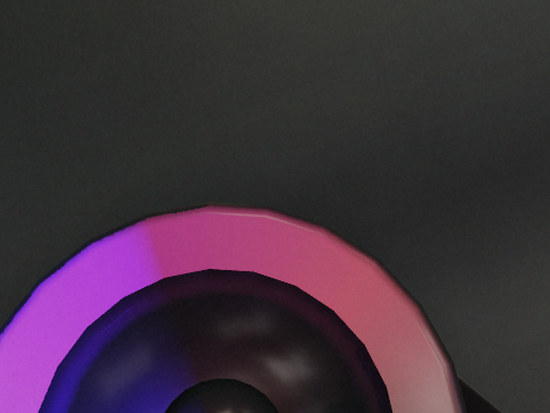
### For point (515,225) and point (195,291), how much farther from the camera is the first, in cm? Leave out the unit.
7.6

### Using depth, how far is point (390,250) from point (99,65), in cm? Leave out the unit.
8.2

### Depth reading at point (33,158), in cm? Leave out the unit.
16.4

### Camera distance of point (390,250), in cm? Leave out the unit.
15.9

### Let me know the depth of point (99,65). Report lengths in cm. Leave out the unit.
17.2

### Camera-to-point (386,124) range, in cm? Leave out the unit.
16.8

### Checking: how far is point (39,270) from my camera right now, in cm? Leave out the unit.
15.7

